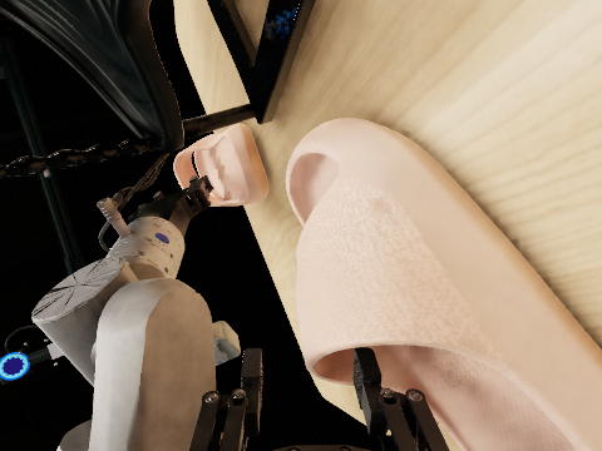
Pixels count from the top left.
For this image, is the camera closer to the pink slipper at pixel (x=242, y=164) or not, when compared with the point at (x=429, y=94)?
no
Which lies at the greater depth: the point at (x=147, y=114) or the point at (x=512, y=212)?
the point at (x=147, y=114)
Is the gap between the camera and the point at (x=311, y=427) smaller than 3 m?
yes
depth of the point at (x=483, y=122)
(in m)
about 0.15 m
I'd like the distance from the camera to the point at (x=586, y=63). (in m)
about 0.11 m
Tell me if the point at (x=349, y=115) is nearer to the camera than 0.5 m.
yes
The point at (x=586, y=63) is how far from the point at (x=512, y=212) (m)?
about 0.06 m
